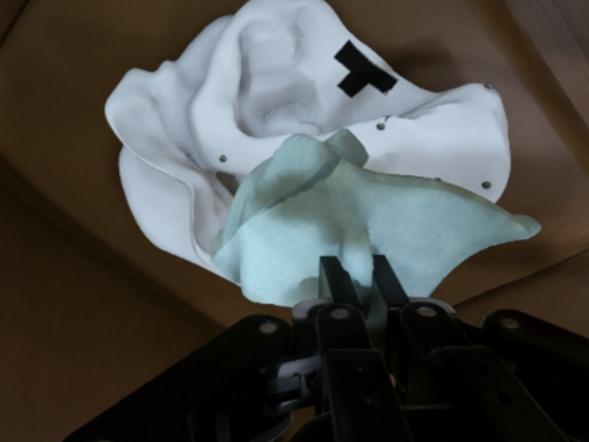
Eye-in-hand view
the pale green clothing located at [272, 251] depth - 7.4 inches
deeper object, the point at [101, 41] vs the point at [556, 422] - the point at [101, 41]
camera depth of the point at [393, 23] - 17.0 inches
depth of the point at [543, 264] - 24.0 inches
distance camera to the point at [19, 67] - 20.0 inches
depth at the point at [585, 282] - 24.1 inches
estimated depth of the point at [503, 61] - 17.9 inches
